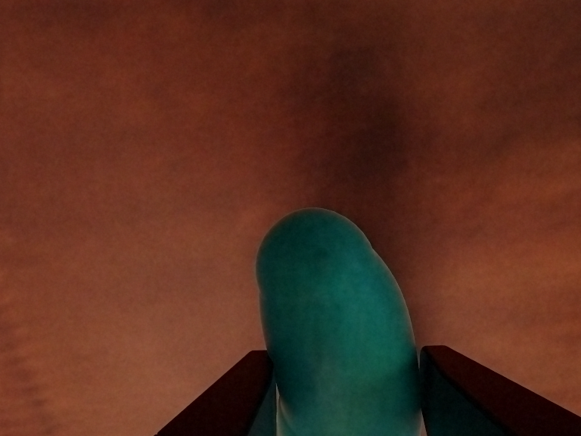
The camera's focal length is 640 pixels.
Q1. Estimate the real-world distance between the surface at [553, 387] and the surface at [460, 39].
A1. 78 millimetres

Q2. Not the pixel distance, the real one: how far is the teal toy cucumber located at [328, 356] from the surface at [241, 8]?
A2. 61 millimetres

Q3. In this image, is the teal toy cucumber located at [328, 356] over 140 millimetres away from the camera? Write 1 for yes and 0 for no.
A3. 0

